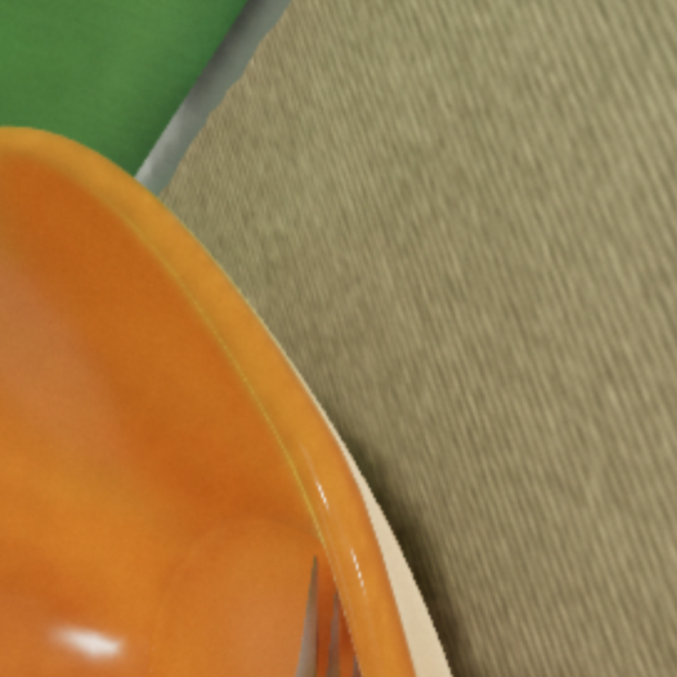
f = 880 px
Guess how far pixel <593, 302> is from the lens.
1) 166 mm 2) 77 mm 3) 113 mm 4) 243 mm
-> 3
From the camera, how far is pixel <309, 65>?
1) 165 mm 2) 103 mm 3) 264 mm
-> 1
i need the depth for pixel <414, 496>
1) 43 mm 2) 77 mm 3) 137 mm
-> 3
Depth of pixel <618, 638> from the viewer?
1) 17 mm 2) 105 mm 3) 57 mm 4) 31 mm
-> 2
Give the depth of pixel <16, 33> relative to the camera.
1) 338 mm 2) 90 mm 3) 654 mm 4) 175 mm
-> 4
